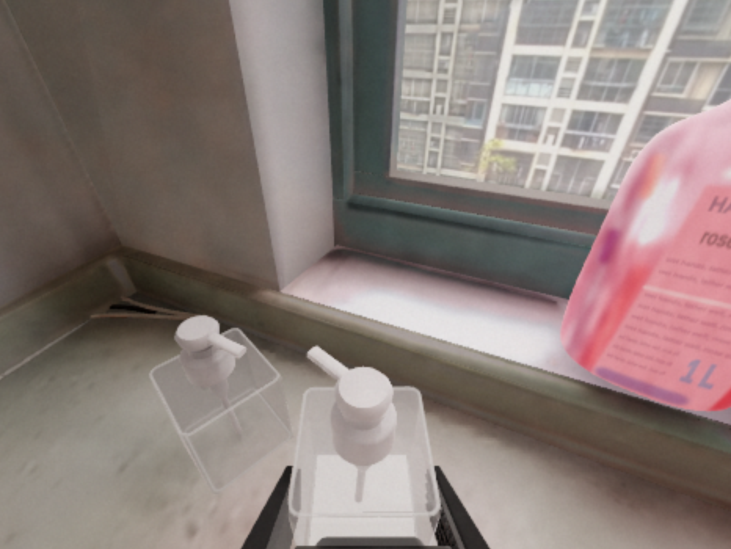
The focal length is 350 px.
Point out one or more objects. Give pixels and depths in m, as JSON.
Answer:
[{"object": "small clear bottle", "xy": [229, 432], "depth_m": 0.205}]

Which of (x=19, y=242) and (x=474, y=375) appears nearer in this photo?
(x=474, y=375)

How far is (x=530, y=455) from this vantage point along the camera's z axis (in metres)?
0.252

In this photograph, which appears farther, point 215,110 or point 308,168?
point 308,168

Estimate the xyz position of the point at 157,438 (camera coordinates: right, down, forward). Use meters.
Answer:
(-0.158, 0.125, 0.257)

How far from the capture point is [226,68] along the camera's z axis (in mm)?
228

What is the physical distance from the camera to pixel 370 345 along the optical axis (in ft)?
0.925

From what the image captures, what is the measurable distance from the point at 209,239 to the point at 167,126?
10.0 cm

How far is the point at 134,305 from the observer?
14.97 inches

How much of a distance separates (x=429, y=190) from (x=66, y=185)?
0.351m

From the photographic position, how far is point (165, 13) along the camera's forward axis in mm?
225

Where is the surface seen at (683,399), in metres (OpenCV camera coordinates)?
(0.197, 0.078, 0.218)

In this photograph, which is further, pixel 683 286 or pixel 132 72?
pixel 132 72

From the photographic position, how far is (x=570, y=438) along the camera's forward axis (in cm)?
24.7

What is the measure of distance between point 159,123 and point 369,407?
27.8 cm

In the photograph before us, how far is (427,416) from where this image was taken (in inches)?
10.87

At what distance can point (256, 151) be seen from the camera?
25.5 centimetres

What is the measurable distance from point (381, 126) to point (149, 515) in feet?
1.148
